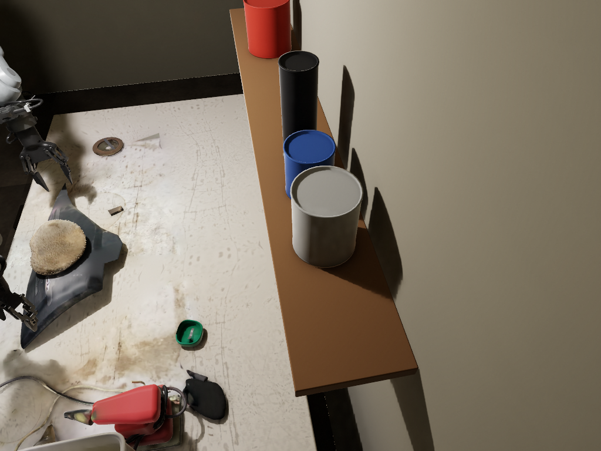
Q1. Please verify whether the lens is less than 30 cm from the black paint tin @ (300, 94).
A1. No.

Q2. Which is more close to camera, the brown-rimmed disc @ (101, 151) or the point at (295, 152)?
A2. The point at (295, 152).

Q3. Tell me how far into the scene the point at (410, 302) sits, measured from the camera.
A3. 52.3 cm.

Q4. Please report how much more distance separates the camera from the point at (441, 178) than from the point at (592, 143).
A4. 17.4 cm.

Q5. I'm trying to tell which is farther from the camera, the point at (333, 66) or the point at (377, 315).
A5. The point at (333, 66).

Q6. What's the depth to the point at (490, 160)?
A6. 30.7 cm.

